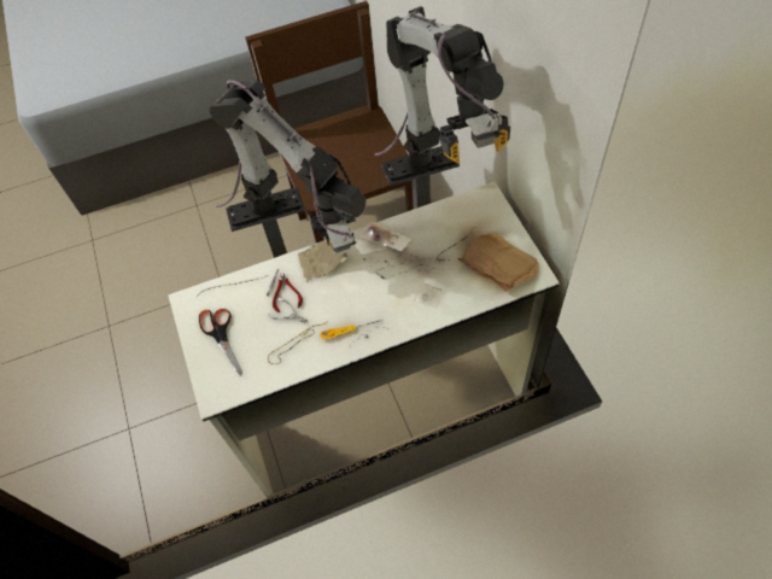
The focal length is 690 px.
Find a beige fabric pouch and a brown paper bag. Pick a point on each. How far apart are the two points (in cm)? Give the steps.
Beige fabric pouch: at (309, 259), depth ≈ 183.0 cm
Brown paper bag: at (493, 250), depth ≈ 177.0 cm
Offset across the image ≈ 48.2 cm
Depth offset = 183.0 − 177.0 = 6.0 cm
Distance = √(offset across the image² + depth offset²) = √(48.2² + 6.0²) = 48.6 cm
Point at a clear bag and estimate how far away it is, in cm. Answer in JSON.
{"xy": [432, 297], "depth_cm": 173.4}
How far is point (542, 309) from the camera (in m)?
1.84
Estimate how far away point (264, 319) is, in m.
1.74
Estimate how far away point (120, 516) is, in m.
2.24
